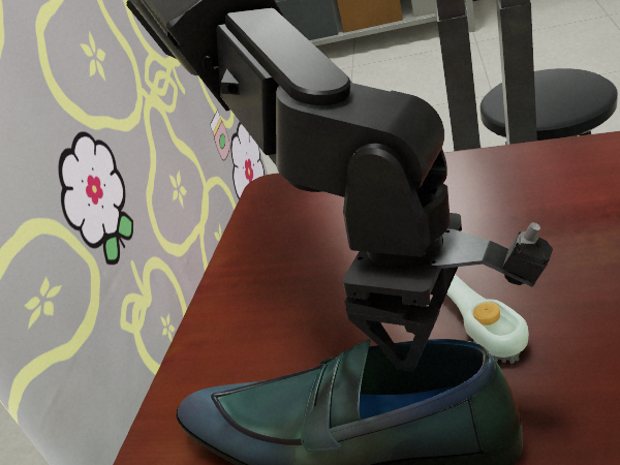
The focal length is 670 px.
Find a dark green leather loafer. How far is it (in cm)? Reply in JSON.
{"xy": [339, 433], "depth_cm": 53.5}
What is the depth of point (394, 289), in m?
0.470
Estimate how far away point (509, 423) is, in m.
0.523
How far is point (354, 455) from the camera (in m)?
0.547
